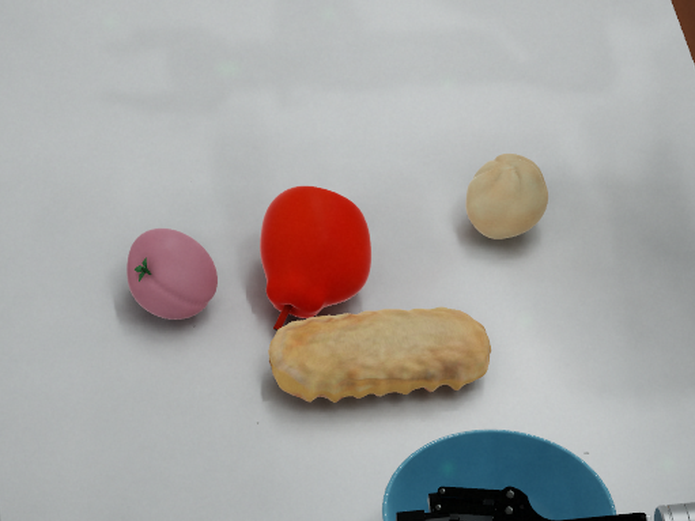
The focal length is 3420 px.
The distance of the pink tomato at <174, 272> from the bread at <367, 342> is about 0.15 metres.
The distance of the red pear shaped fruit at <299, 253> from the beige round food at <522, 196> is about 0.18 metres.
The distance of the spot at pixel <99, 3> from the spot at pixel <264, 109> is about 0.17 metres.
The distance of the spot at pixel <359, 346> from the spot at pixel <226, 391> is about 0.10 metres.
The distance of the spot at pixel <585, 140> from the spot at pixel <433, 263> is about 0.18 metres.
Seen from the camera, the red pear shaped fruit at <299, 253> lies at a depth of 2.38 metres.
The distance from the camera to the pink tomato at <174, 272> is 2.38 metres.
